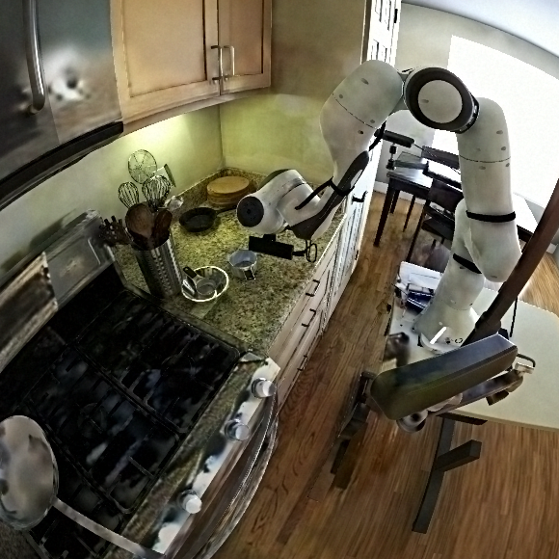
What's the camera-distance offset of the bowl near (187,287) beyond the cast iron stove grates near (143,469)?
A) 36.2 centimeters
B) 16.5 centimeters
Answer:
A)
What's the camera-distance offset of pixel (108,441) beyond pixel (166,497)?
A) 8.1 centimeters
B) 17.0 centimeters
Answer:
A)
What's the camera-distance offset of pixel (238,258) beyond the silver pan near (27,459)?
A) 27.8 centimeters
B) 53.1 centimeters
Answer:
B)
